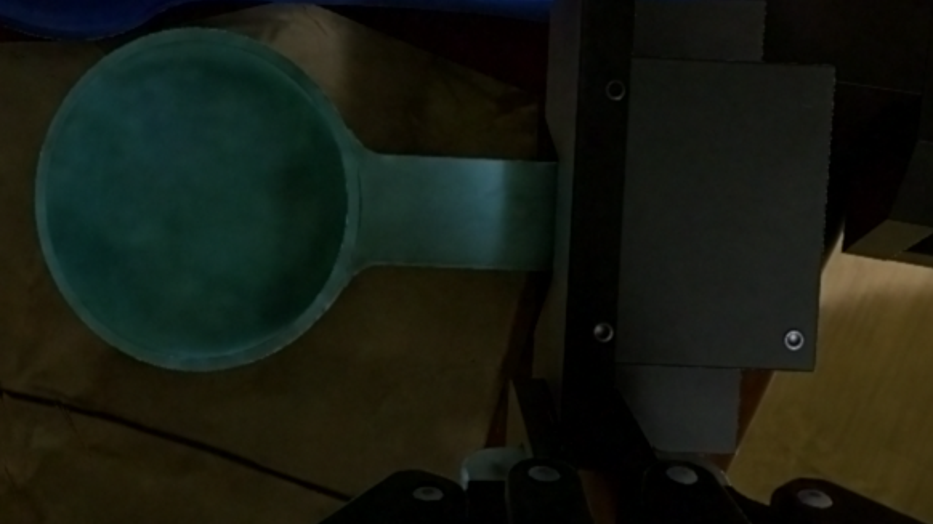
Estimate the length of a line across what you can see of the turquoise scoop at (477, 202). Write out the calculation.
Real size ≈ 16.1 cm
Edge pixels: (36, 173), (823, 226)
Size in the image = √((823 − 36)² + (226 − 173)²) = 789 px
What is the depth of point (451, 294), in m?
0.218
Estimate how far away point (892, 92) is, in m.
0.179
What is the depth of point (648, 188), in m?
0.141
